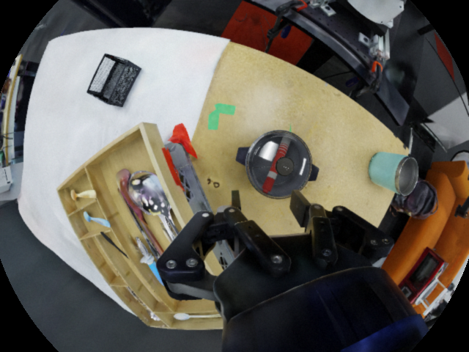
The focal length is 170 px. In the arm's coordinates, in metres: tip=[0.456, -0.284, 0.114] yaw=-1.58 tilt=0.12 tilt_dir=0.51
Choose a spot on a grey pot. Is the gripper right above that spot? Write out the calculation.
Grey pot: at (241, 154)
Going straight down, the gripper lands at: (256, 174)
Error right in the image ≈ -0.025 m
Error up in the image ≈ 0.032 m
Image right, in the arm's axes = (cos(yaw), sin(yaw)) = (cos(-1.58), sin(-1.58)) = (-0.009, -1.000)
Image up, in the arm's axes = (-sin(yaw), cos(yaw)) = (1.000, -0.009)
Move = error right * image right + error up * image up = -0.025 * (-0.009, -1.000) + 0.032 * (1.000, -0.009) = (0.032, 0.025) m
New position = tip + move = (0.456, -0.284) + (0.032, 0.025) = (0.488, -0.259) m
Length of the move = sqrt(0.032^2 + 0.025^2) = 0.041 m
Lined up (within 0.02 m)? 0.041 >= 0.02, so no
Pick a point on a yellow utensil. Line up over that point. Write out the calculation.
Yellow utensil: at (92, 193)
Going straight down, the gripper lands at: (256, 174)
Error right in the image ≈ -0.276 m
Error up in the image ≈ -0.018 m
Image right, in the arm's axes = (cos(yaw), sin(yaw)) = (cos(-1.58), sin(-1.58)) = (-0.009, -1.000)
Image up, in the arm's axes = (-sin(yaw), cos(yaw)) = (1.000, -0.009)
Move = error right * image right + error up * image up = -0.276 * (-0.009, -1.000) + (-0.018) * (1.000, -0.009) = (-0.016, 0.276) m
New position = tip + move = (0.456, -0.284) + (-0.016, 0.276) = (0.440, -0.008) m
Length of the move = sqrt((-0.016)^2 + 0.276^2) = 0.276 m
Lined up before moving (within 0.02 m)? 0.276 >= 0.02, so no
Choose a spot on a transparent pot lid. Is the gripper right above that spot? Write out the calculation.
Transparent pot lid: at (278, 166)
Going straight down, the gripper lands at: (256, 174)
Error right in the image ≈ 0.034 m
Error up in the image ≈ 0.015 m
Image right, in the arm's axes = (cos(yaw), sin(yaw)) = (cos(-1.58), sin(-1.58)) = (-0.009, -1.000)
Image up, in the arm's axes = (-sin(yaw), cos(yaw)) = (1.000, -0.009)
Move = error right * image right + error up * image up = 0.034 * (-0.009, -1.000) + 0.015 * (1.000, -0.009) = (0.015, -0.034) m
New position = tip + move = (0.456, -0.284) + (0.015, -0.034) = (0.471, -0.318) m
Length of the move = sqrt(0.015^2 + (-0.034)^2) = 0.037 m
Lined up (within 0.02 m)? 0.037 >= 0.02, so no
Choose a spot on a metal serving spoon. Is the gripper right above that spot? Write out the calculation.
Metal serving spoon: at (149, 198)
Going straight down, the gripper lands at: (256, 174)
Error right in the image ≈ -0.164 m
Error up in the image ≈ -0.027 m
Image right, in the arm's axes = (cos(yaw), sin(yaw)) = (cos(-1.58), sin(-1.58)) = (-0.009, -1.000)
Image up, in the arm's axes = (-sin(yaw), cos(yaw)) = (1.000, -0.009)
Move = error right * image right + error up * image up = -0.164 * (-0.009, -1.000) + (-0.027) * (1.000, -0.009) = (-0.026, 0.164) m
New position = tip + move = (0.456, -0.284) + (-0.026, 0.164) = (0.430, -0.120) m
Length of the move = sqrt((-0.026)^2 + 0.164^2) = 0.166 m
Lined up (within 0.02 m)? 0.166 >= 0.02, so no
